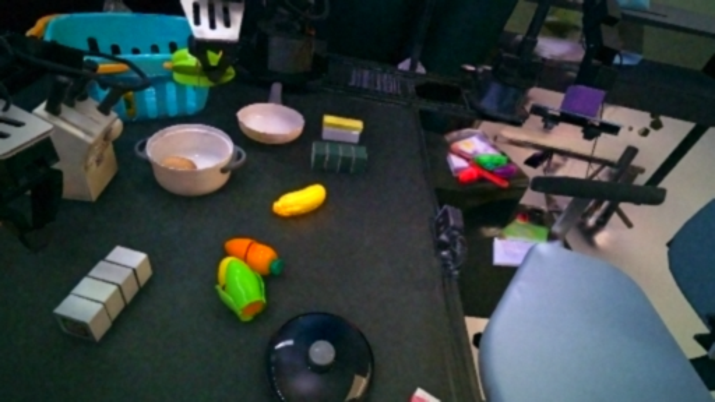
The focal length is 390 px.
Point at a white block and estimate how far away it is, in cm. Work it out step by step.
Location: (127, 293)
Edge pixels: (97, 264), (136, 292)
Size in pixels = sqrt((136 - 97)^2 + (292 - 264)^2) = 48 px
Physical size: about 5.0 cm
Distance from the camera = focal length * physical size / size in pixels = 390 * 5.0 / 48 = 40.6 cm
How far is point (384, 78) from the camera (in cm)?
101.0
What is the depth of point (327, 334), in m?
0.434
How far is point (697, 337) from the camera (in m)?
0.329
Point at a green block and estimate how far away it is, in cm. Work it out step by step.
Location: (330, 164)
Edge pixels: (333, 142), (333, 171)
Size in pixels = 171 - 142 = 29 px
Physical size: about 5.0 cm
Distance from the camera = focal length * physical size / size in pixels = 390 * 5.0 / 29 = 67.2 cm
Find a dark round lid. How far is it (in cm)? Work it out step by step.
Location: (309, 358)
Edge pixels: (264, 357), (373, 357)
Size in pixels = 373 - 264 = 109 px
Physical size: about 11.7 cm
Distance from the camera = focal length * physical size / size in pixels = 390 * 11.7 / 109 = 41.9 cm
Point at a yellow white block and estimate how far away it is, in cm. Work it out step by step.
Location: (349, 124)
Edge pixels: (322, 120), (362, 126)
Size in pixels = sqrt((362 - 322)^2 + (126 - 120)^2) = 40 px
Physical size: about 7.7 cm
Distance from the camera = focal length * physical size / size in pixels = 390 * 7.7 / 40 = 75.1 cm
